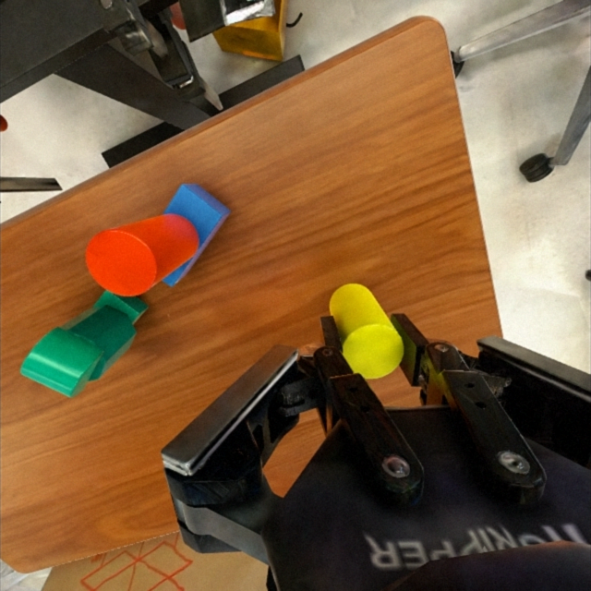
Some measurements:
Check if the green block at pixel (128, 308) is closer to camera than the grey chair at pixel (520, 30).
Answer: Yes
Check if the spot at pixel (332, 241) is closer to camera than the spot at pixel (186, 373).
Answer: Yes
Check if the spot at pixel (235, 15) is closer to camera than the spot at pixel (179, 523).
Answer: No
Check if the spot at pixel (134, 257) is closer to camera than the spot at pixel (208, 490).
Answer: No
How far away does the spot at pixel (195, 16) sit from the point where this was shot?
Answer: 193 mm
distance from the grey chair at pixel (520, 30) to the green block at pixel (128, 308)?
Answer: 974 mm
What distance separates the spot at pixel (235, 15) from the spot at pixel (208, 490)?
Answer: 252 mm
